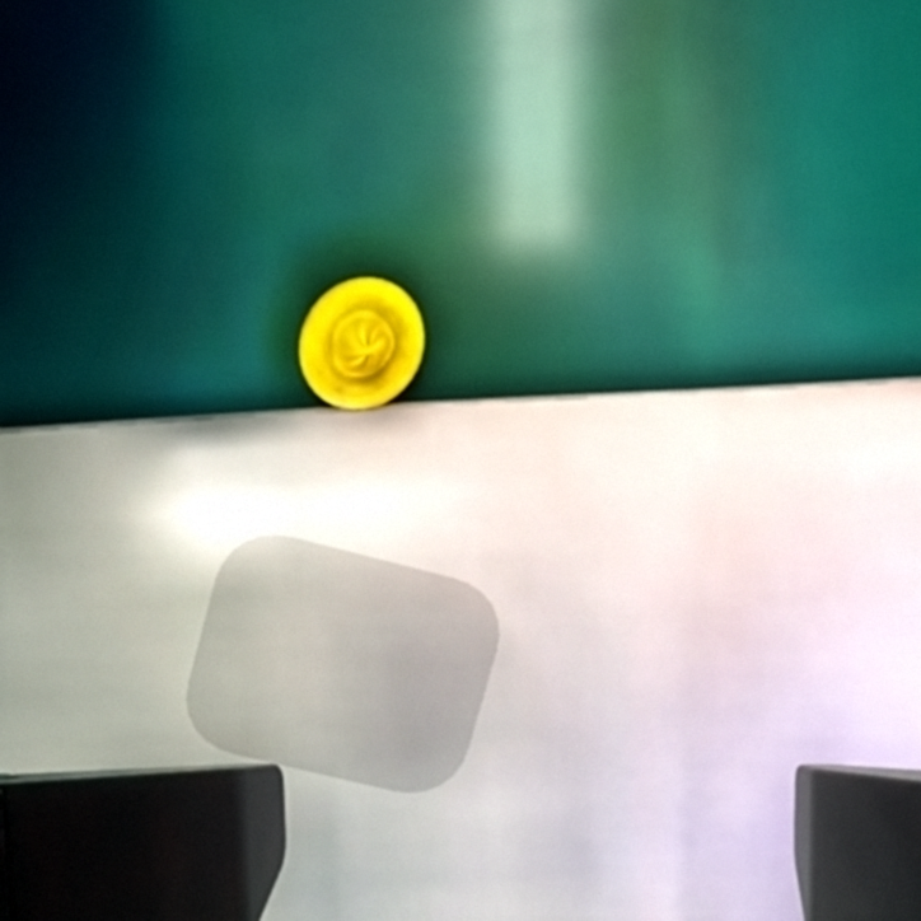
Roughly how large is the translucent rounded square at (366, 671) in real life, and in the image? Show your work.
True span ≈ 4.4 cm
Edges: (202, 629), (482, 701)
Apparent span = √((482 − 202)² + (701 − 629)²) = 289 px
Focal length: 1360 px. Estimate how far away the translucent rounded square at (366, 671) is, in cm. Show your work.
Depth = focal length × true span ÷ apparent span = 1360 × 4.4 ÷ 289 = 20.7 cm
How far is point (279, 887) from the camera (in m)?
0.217
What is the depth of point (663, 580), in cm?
21.6
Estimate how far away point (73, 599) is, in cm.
20.6
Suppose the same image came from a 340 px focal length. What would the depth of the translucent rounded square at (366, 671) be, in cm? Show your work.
Depth = focal length × true span ÷ apparent span = 340 × 4.4 ÷ 289 = 5.2 cm
